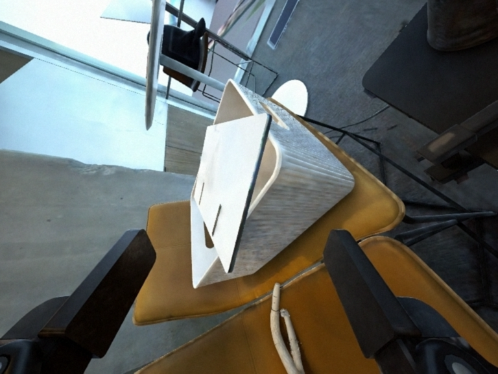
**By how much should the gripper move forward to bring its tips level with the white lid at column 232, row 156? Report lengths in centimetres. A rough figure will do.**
That'd be 16 centimetres.

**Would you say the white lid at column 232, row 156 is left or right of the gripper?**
Looks like left.

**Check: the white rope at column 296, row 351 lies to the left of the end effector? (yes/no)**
no

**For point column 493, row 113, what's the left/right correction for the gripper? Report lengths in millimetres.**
194 millimetres to the right.

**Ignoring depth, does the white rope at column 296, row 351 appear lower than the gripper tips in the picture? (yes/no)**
Yes.

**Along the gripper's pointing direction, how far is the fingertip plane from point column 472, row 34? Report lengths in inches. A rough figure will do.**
It's 5 inches.

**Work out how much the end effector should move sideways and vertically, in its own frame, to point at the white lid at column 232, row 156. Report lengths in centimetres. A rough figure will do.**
Shift 2 centimetres to the left and 2 centimetres down.

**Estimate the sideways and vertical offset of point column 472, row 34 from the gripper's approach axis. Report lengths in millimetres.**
To center point column 472, row 34 on the tool axis, the gripper moves 216 millimetres to the right and 108 millimetres up.

